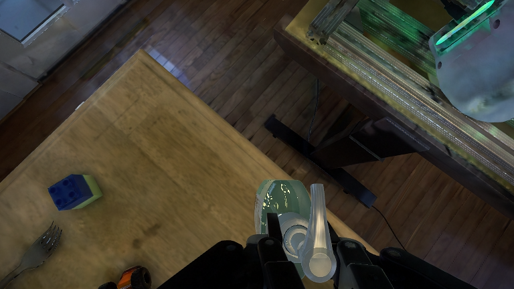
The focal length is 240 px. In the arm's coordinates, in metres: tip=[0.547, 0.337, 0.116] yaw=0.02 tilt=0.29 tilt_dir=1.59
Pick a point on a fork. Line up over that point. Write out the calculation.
Fork: pixel (39, 250)
Going straight down, the gripper lands at: (281, 213)
Error right in the picture ≈ -0.301 m
Error up in the picture ≈ -0.069 m
Picture right, in the arm's axes = (cos(yaw), sin(yaw)) = (cos(0.02), sin(0.02)) = (1.000, 0.020)
Picture up, in the arm's axes = (-sin(yaw), cos(yaw)) = (-0.020, 1.000)
Move = error right * picture right + error up * picture up = -0.301 * (1.000, 0.020) + (-0.069) * (-0.020, 1.000) = (-0.300, -0.075) m
Target = tip + move = (0.547, 0.337) + (-0.300, -0.075) = (0.247, 0.262) m
Length of the move = sqrt((-0.300)^2 + (-0.075)^2) = 0.309 m
Lined up before the move (within 0.02 m)? 0.309 >= 0.02, so no
